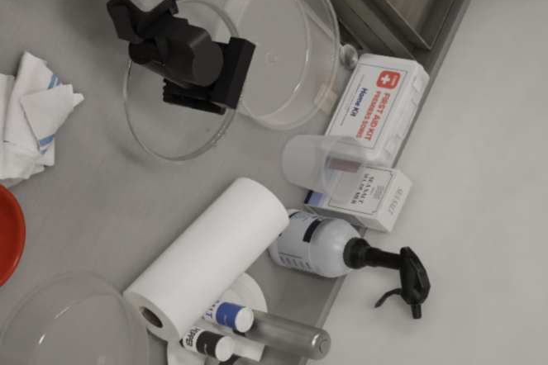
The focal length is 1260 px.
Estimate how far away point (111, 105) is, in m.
1.888
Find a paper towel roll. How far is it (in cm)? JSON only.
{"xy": [240, 223], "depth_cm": 200.4}
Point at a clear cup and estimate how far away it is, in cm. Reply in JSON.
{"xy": [337, 164], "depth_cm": 221.7}
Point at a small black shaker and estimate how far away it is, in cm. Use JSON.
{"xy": [196, 337], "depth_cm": 203.2}
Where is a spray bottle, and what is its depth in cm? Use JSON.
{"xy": [332, 247], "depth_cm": 209.9}
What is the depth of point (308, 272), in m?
2.226
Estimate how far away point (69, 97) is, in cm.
180.6
